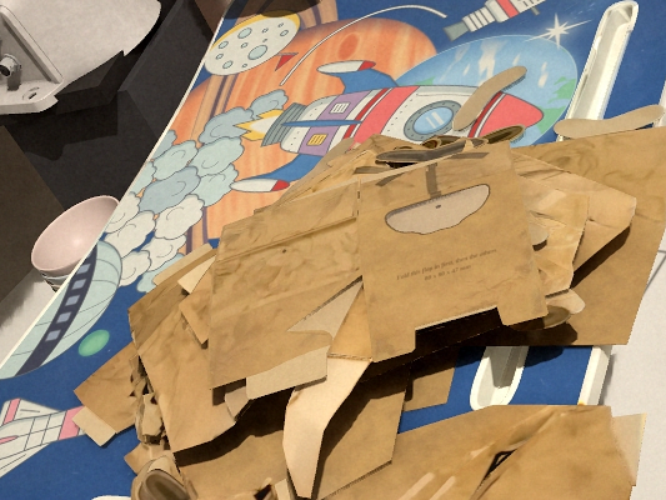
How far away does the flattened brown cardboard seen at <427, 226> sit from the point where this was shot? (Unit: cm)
59.4 centimeters
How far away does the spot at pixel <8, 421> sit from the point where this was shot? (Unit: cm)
71.1 centimeters
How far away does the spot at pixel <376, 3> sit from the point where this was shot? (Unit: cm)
90.4 centimeters
